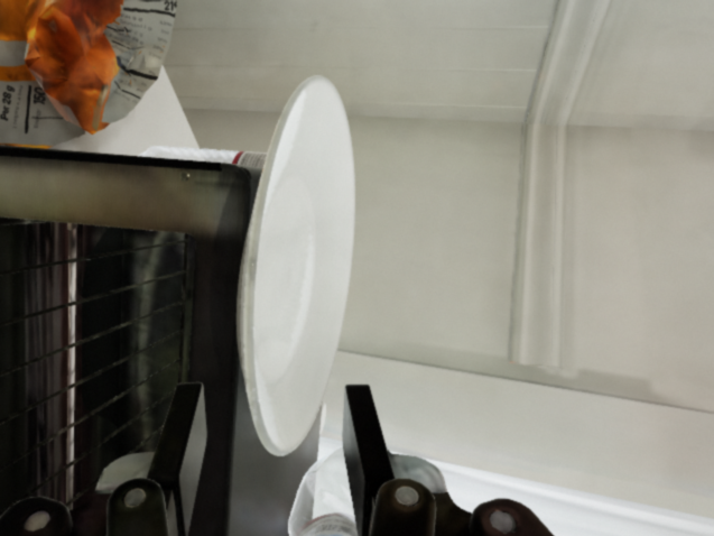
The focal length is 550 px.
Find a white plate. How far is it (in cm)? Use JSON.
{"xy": [317, 239], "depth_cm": 30.7}
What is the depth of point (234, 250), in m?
0.225
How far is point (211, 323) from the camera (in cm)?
23.1
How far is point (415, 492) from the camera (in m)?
0.115
